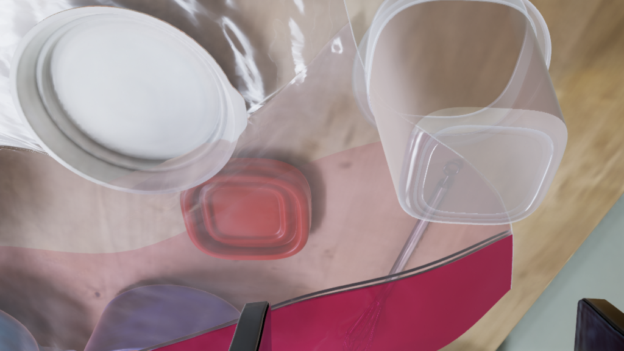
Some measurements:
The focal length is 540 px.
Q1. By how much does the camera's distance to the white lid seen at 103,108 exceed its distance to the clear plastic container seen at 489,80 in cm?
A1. 8.0 cm.

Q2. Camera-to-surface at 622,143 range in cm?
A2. 26.2 cm.

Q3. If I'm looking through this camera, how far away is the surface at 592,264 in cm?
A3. 31.8 cm.

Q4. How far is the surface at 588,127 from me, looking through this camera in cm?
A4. 25.6 cm.

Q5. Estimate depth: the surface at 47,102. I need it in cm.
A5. 24.1 cm.

